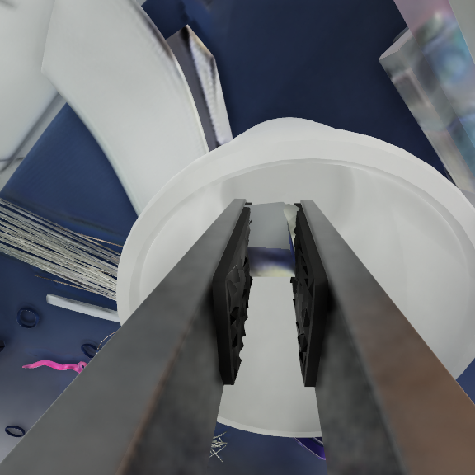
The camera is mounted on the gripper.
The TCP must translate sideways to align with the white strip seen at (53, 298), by 17.1 cm left.
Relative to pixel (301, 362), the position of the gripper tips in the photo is higher.
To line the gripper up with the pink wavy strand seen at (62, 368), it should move 20.0 cm left and 17.2 cm down.
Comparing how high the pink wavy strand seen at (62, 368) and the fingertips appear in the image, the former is lower.
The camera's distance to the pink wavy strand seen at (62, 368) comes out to 22.4 cm.
